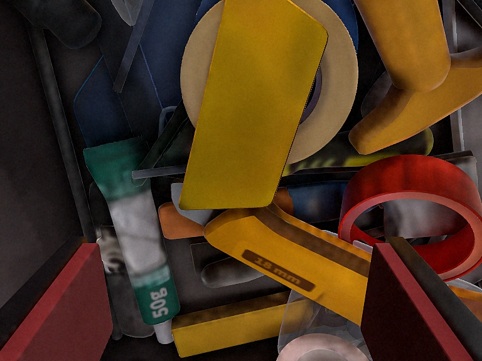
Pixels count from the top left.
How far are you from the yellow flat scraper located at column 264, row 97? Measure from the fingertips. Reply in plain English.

Estimated at 9.0 centimeters.

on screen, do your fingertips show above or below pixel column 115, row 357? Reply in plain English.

In the image, the fingertips are above pixel column 115, row 357.

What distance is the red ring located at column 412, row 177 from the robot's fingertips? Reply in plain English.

11.9 centimeters from the fingertips.

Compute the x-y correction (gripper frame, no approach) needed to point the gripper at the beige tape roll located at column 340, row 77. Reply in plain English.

To line the gripper up with the beige tape roll located at column 340, row 77 in its own frame, it should move 4.1 centimeters right and 3.6 centimeters up.

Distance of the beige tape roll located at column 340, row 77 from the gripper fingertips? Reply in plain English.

My estimate: 10.2 centimeters.

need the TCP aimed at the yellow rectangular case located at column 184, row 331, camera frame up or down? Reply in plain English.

Looks like down.

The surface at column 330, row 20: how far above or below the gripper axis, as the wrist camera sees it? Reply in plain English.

Roughly 5.7 centimeters up.

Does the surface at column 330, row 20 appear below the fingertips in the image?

No.

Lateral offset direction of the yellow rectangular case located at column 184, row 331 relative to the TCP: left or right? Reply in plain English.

For the yellow rectangular case located at column 184, row 331, it's left.

